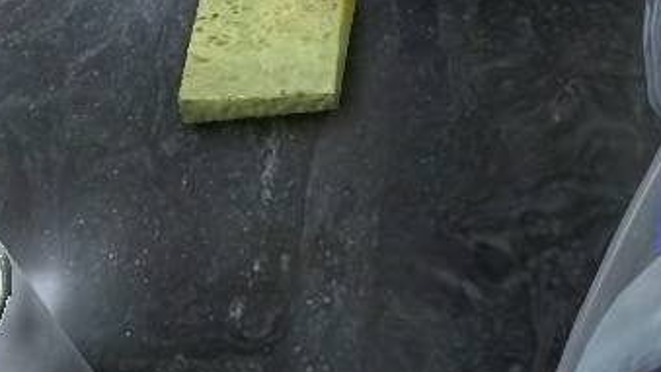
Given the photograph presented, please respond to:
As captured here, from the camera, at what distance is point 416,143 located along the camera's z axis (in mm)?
447

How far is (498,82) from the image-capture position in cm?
46.0

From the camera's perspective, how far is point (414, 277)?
0.401 metres

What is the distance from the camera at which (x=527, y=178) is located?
0.420 m

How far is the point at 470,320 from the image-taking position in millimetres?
382

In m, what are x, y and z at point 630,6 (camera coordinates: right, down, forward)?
(0.146, -0.088, 0.475)

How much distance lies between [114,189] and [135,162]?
0.055 feet

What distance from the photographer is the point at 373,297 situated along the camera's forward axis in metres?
0.399

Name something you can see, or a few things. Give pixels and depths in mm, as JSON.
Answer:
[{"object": "yellow kitchen sponge", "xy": [229, 47], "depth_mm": 494}]

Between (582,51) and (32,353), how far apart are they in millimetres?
273

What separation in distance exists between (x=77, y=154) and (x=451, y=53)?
0.180 m

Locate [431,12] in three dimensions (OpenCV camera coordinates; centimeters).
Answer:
(5.1, -8.7, 50.2)

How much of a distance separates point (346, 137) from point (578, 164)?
4.17 inches

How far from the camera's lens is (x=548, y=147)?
0.429 m

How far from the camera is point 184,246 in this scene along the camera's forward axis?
437mm
